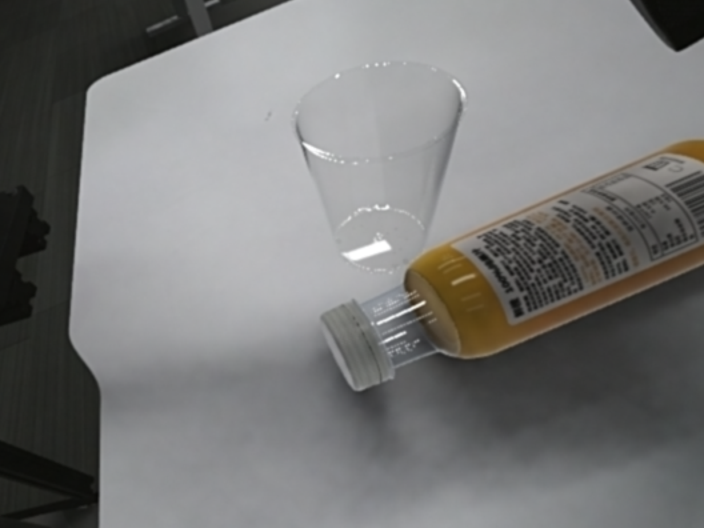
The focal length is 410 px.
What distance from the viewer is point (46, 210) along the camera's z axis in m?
1.397

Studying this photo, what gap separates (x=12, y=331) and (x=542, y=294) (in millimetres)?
1469

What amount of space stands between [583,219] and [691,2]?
0.080 m

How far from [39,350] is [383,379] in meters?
1.290

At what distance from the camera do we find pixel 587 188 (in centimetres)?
22.6

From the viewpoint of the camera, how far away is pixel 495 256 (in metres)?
0.202

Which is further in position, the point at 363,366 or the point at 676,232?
the point at 676,232

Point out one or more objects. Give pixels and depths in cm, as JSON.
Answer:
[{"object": "orange juice bottle", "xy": [590, 262], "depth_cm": 20.6}, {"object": "transparent cup", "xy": [411, 120], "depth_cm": 23.8}]

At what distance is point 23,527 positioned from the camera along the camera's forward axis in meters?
0.494

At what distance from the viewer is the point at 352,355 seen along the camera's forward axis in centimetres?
18.8

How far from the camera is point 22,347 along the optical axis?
40.99 inches

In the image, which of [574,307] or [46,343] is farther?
[46,343]

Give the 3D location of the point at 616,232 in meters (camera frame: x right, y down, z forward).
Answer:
(0.096, -0.015, 0.209)

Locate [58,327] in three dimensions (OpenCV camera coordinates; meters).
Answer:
(-0.923, 0.202, 1.080)

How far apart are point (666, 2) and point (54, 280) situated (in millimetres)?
1526

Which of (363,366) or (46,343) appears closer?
(363,366)

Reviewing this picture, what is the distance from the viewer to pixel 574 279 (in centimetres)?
20.4

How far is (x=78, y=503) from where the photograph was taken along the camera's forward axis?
2.425 feet
